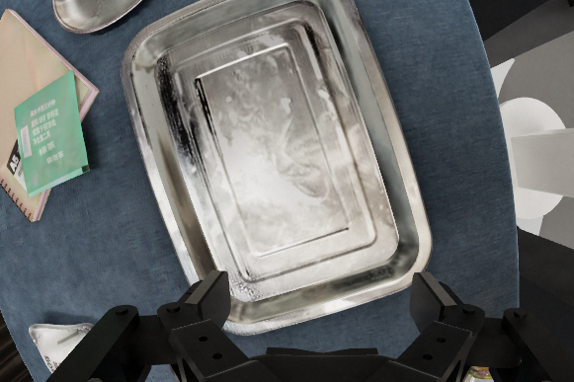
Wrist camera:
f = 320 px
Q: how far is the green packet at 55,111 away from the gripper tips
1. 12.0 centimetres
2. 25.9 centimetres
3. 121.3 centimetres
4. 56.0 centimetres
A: 2
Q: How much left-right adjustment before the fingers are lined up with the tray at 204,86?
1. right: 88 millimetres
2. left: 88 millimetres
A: 2
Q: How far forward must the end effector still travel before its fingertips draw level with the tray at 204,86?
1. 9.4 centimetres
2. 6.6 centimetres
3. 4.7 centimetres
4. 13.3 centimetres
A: 1
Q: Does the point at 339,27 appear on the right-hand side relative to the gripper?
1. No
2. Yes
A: 2
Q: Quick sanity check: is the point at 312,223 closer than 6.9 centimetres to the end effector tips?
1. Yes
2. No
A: 2
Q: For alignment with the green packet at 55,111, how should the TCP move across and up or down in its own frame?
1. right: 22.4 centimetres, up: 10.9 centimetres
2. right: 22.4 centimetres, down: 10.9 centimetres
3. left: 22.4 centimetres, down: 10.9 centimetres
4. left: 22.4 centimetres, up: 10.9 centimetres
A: 4
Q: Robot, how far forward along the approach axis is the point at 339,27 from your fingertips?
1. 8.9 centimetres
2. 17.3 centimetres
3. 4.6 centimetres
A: 1
